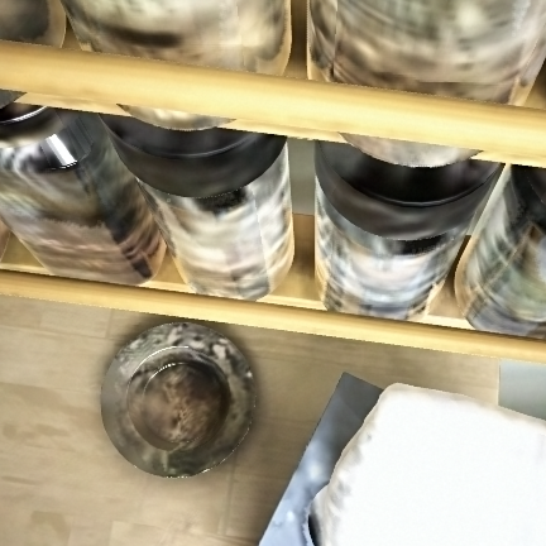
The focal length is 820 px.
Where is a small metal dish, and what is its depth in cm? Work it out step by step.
Position in the image: (175, 386)
Edges: (178, 322), (178, 477)
Size in the image = 477 - 322 = 155 px
Physical size ≈ 8.8 cm
Distance = focal length × physical size / size in the image = 820 × 8.8 / 155 = 46.6 cm
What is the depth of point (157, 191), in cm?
21.0
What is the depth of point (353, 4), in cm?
12.8
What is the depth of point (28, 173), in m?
0.205
